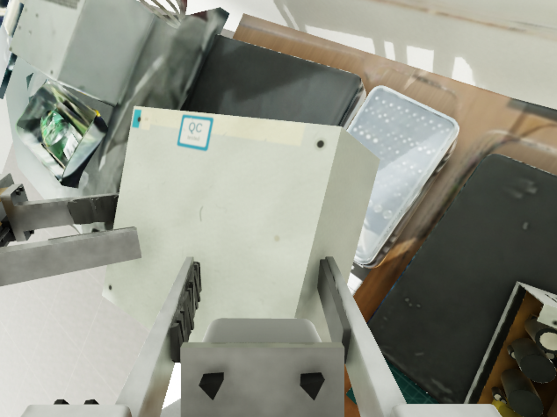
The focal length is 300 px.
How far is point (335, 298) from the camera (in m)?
0.127
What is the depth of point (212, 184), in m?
0.176
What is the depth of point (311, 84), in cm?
36.3
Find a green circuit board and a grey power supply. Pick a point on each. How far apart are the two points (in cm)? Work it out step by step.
Green circuit board: pixel (54, 125), depth ≈ 49.9 cm
Grey power supply: pixel (81, 33), depth ≈ 35.8 cm
Difference across the image ≈ 14.4 cm
Depth difference = 49.9 - 35.8 = 14.1 cm
Total distance = √(difference across the image² + depth difference²) = √(14.4² + 14.1²) = 20.2 cm
